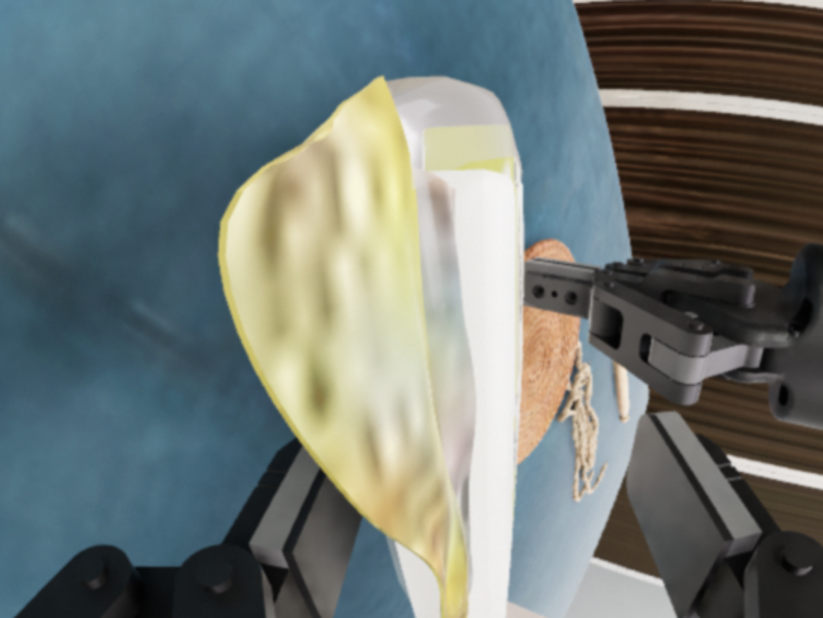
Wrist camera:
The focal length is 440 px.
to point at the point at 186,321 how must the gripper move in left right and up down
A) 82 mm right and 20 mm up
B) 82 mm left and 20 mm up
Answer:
B)
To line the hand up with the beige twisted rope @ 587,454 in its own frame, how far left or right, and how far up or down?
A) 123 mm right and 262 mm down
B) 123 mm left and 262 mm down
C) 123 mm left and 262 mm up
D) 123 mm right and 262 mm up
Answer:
A)
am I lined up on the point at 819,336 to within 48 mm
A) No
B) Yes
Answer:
A)
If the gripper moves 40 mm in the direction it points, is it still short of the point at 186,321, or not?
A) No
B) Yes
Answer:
A)
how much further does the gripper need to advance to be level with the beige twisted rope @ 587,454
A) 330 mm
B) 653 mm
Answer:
A)
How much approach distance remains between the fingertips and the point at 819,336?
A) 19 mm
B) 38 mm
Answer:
B)
